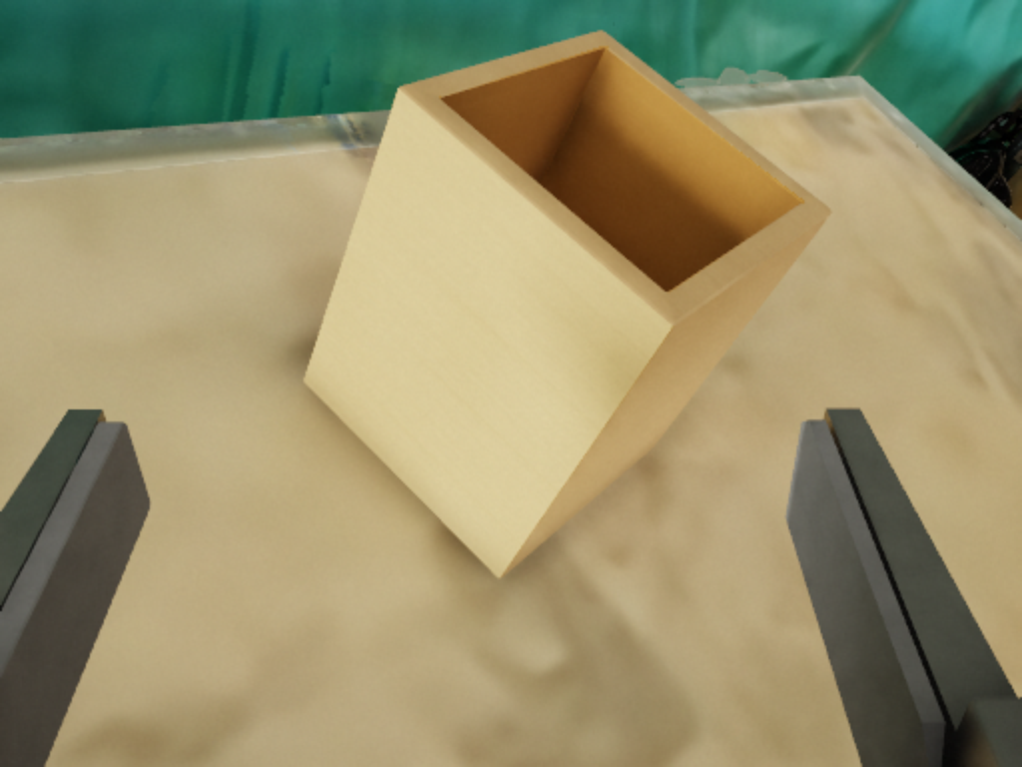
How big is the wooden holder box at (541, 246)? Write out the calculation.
Actual size ≈ 12.5 cm
Opposite edges: (377, 457), (670, 82)
Apparent size = sqrt((670 - 377)^2 + (457 - 82)^2) = 476 px
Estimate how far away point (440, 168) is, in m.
0.213
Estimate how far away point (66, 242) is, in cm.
28.2
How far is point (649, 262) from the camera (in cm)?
27.9
